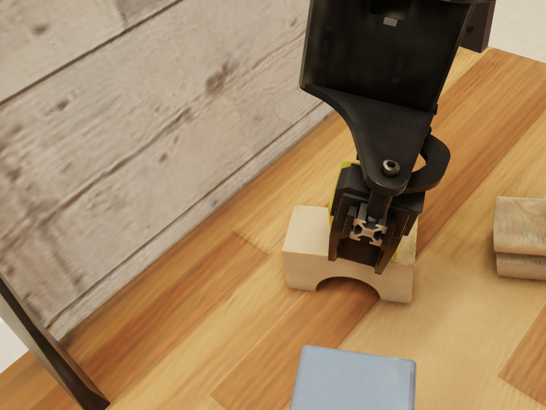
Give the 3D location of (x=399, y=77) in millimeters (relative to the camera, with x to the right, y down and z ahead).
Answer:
(39, -40, 170)

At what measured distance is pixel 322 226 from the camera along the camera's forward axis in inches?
10.08

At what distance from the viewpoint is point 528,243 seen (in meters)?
0.241

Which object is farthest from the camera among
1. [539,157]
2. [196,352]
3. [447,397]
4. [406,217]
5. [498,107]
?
[498,107]

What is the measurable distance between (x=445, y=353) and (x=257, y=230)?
11.5 centimetres

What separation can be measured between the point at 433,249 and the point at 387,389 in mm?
156

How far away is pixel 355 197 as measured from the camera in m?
0.173

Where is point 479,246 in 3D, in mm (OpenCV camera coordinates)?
(104, 21, 274)

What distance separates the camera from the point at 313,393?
0.434ft

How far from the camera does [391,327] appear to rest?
25.0 cm

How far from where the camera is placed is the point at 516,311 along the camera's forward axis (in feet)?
0.812

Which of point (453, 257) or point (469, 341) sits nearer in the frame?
point (469, 341)

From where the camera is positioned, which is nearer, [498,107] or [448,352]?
[448,352]

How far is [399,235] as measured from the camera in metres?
0.180

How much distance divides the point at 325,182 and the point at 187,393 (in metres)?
0.141

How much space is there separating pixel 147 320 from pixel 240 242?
0.206 ft

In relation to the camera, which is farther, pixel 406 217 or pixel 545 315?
pixel 545 315

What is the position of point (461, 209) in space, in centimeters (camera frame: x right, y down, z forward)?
(10.1, 0.2, 29.2)

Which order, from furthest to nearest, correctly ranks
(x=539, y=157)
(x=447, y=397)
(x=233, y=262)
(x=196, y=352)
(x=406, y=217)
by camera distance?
(x=539, y=157), (x=233, y=262), (x=196, y=352), (x=447, y=397), (x=406, y=217)

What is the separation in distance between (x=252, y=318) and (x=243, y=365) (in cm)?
2.4

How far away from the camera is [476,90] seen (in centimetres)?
35.8

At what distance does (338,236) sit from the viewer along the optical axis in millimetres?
191

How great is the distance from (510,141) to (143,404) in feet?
0.812
